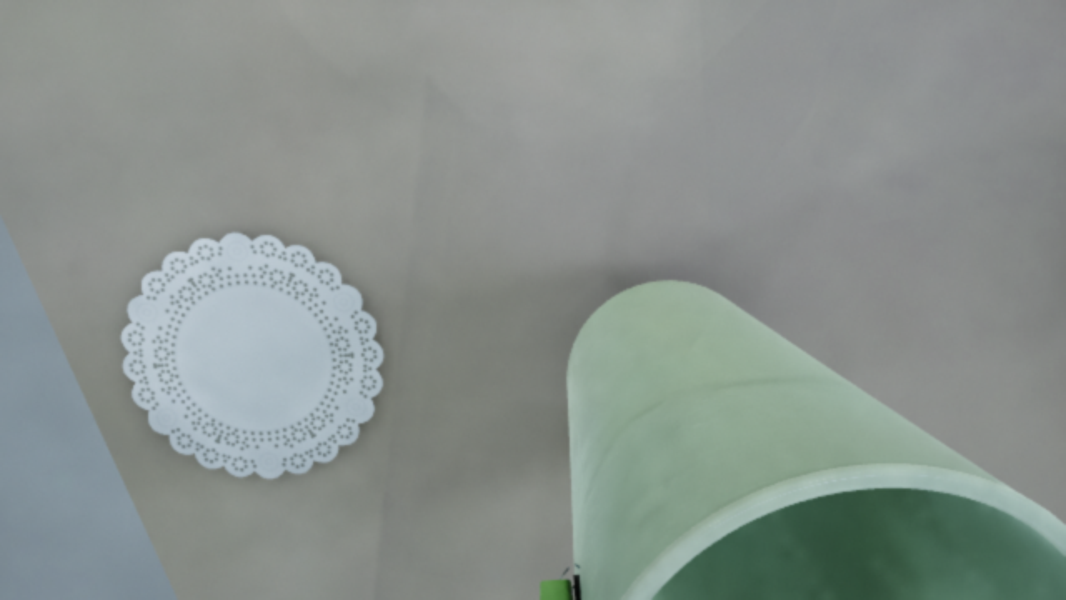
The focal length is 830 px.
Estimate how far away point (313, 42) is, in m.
0.290
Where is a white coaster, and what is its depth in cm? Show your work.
Position in the image: (303, 362)
Edge pixels: (126, 355), (382, 355)
Size in pixels = 382 - 126 = 256 px
Actual size ≈ 9.7 cm
Distance = focal length · actual size / size in pixels = 830 · 9.7 / 256 = 31.4 cm
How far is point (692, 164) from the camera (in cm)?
30.5
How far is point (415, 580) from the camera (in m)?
0.346
